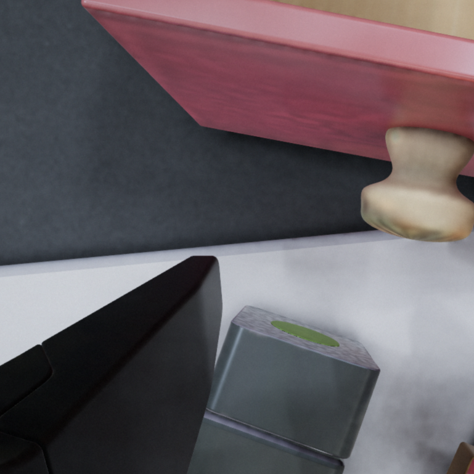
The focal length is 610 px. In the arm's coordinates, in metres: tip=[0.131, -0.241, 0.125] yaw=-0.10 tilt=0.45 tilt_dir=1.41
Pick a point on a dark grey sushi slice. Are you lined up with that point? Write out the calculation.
Dark grey sushi slice: at (318, 405)
Spot straight below the gripper: (338, 267)
Offset right in the image ≈ -0.006 m
Offset up in the image ≈ -0.029 m
Image right, in the arm's axes = (cos(yaw), sin(yaw)) = (cos(-0.10), sin(-0.10)) = (0.995, -0.100)
Image up, in the arm's axes = (-sin(yaw), cos(yaw)) = (0.100, 0.995)
Move = offset right · image right + offset up · image up = -0.006 · (0.995, -0.100) + (-0.029) · (0.100, 0.995) = (-0.009, -0.028) m
New position = tip + move = (0.131, -0.241) + (-0.009, -0.028) = (0.122, -0.269) m
Length of the move = √((-0.009)² + (-0.028)²) = 0.029 m
Lined up (within 0.02 m)? 0.029 ≥ 0.02, so no
